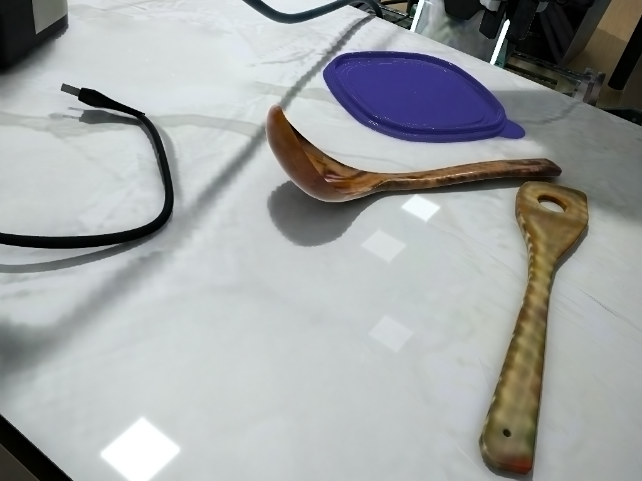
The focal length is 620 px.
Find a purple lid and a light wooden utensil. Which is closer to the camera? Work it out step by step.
Purple lid: at (459, 115), depth ≈ 60.4 cm
Light wooden utensil: at (555, 238), depth ≈ 46.6 cm
Comparison: 46.6 < 60.4
Closer: light wooden utensil
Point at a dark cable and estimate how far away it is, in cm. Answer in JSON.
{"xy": [263, 7], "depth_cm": 48.8}
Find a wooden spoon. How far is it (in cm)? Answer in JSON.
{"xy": [344, 178], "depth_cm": 48.1}
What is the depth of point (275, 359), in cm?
34.3
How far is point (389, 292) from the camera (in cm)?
40.1
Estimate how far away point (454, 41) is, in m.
1.034
